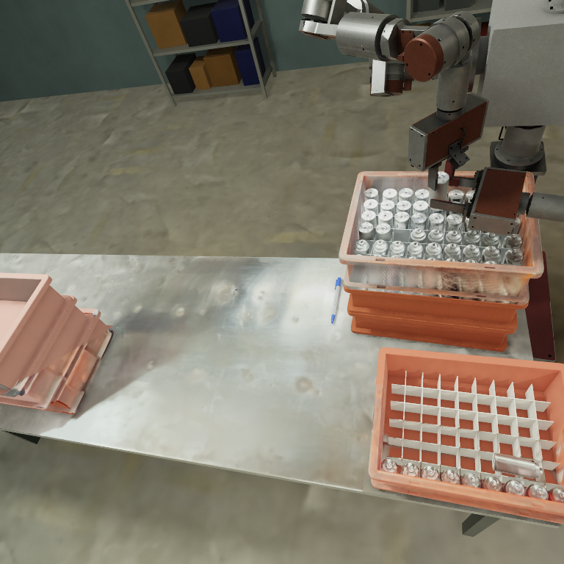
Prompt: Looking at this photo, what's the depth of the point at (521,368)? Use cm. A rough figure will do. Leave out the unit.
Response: 101

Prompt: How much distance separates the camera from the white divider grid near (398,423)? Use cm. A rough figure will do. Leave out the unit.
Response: 107

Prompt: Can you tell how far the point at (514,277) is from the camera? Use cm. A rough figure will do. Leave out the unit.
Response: 92

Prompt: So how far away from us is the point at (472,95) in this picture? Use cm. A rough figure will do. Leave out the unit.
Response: 79

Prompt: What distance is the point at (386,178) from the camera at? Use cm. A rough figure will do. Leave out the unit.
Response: 116

